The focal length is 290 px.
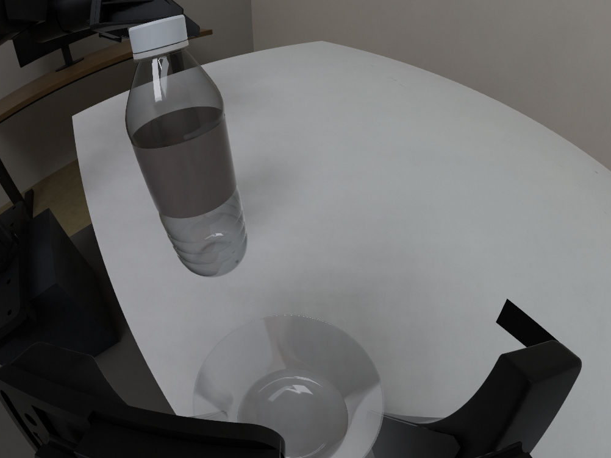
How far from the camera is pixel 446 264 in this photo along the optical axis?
0.227 m

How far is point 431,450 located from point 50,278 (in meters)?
0.313

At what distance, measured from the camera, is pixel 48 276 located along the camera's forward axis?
0.204 meters

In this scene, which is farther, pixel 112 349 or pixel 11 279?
pixel 112 349

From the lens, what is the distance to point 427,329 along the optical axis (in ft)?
0.615

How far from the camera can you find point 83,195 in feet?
4.700

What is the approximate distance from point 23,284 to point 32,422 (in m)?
0.268

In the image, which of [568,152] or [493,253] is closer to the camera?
[493,253]

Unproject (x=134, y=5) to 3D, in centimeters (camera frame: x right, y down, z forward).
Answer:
(-15.4, -20.3, 17.9)

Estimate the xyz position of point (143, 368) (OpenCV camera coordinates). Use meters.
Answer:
(-0.189, 0.163, 0.281)

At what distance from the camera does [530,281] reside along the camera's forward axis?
21.1 cm

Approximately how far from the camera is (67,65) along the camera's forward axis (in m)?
1.116

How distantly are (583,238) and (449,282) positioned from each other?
0.764ft

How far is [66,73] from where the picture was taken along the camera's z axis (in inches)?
37.71

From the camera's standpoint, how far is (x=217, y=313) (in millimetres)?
195

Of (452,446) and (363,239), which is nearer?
(452,446)

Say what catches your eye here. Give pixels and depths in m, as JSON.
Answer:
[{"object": "clear bottle", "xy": [212, 231], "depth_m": 0.175}]

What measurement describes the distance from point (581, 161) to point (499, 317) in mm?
484
